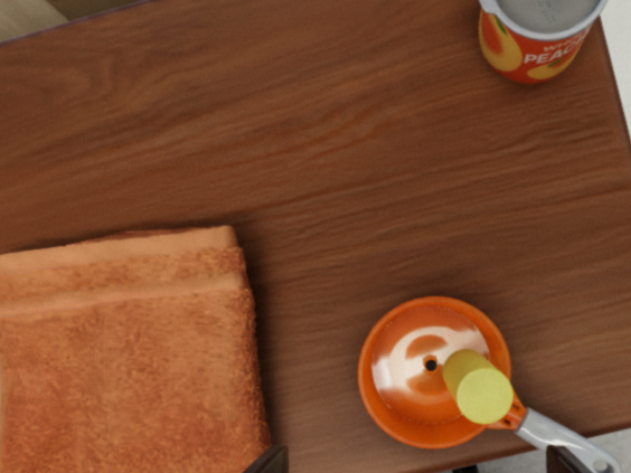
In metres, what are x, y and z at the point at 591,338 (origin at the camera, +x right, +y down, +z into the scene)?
(0.173, 0.063, 0.283)

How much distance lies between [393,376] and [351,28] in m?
0.224

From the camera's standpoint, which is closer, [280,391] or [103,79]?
[280,391]

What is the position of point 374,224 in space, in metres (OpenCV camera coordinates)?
(0.040, -0.007, 0.326)

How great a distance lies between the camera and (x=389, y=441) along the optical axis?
1.010ft

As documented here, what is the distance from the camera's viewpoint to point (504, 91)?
31.4 centimetres

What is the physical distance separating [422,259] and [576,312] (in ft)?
0.340

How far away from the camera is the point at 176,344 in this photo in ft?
1.071

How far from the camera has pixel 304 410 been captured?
324 mm

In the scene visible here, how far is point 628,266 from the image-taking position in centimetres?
28.2

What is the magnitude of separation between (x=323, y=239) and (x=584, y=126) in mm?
180

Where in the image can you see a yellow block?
[487,399]

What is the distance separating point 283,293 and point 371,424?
0.103 metres

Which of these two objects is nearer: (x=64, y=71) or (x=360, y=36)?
(x=360, y=36)

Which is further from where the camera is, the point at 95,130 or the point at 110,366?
the point at 95,130

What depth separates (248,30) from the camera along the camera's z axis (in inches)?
14.18

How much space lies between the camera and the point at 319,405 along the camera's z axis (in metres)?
0.322

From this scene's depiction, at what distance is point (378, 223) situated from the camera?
32.5 cm
